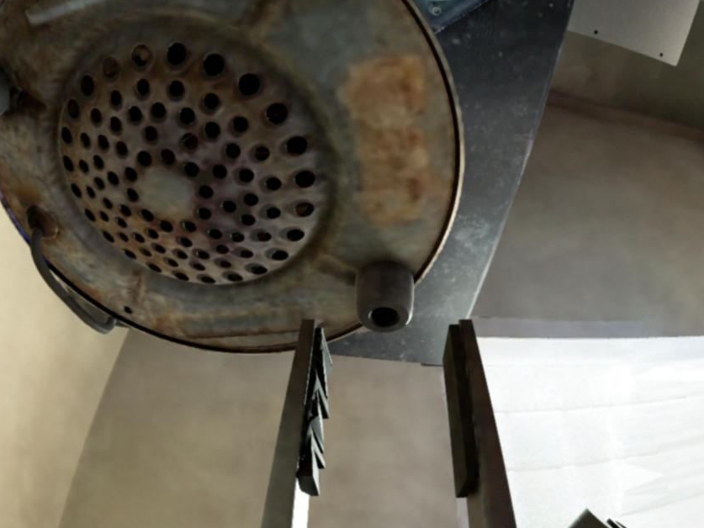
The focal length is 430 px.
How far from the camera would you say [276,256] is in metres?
0.22

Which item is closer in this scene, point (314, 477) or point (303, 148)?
point (314, 477)

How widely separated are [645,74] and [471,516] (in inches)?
65.55

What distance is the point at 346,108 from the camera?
0.11 metres

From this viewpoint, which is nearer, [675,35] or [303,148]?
[303,148]

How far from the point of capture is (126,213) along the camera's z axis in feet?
0.66

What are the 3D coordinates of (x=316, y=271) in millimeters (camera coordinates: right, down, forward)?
(-13, 3, 154)

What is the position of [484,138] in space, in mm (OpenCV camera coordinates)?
(90, -87, 281)

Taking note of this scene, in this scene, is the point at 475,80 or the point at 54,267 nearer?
the point at 54,267

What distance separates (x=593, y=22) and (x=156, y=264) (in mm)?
1017

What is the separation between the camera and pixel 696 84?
117.5cm

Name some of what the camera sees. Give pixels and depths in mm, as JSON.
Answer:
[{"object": "dark power cord", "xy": [40, 266], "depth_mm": 145}]

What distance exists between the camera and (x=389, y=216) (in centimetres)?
13.6

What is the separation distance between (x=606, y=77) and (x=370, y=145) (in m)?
1.54

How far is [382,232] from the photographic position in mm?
141

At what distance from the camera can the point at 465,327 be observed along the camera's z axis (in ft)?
0.40

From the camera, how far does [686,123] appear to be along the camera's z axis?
129.5 centimetres
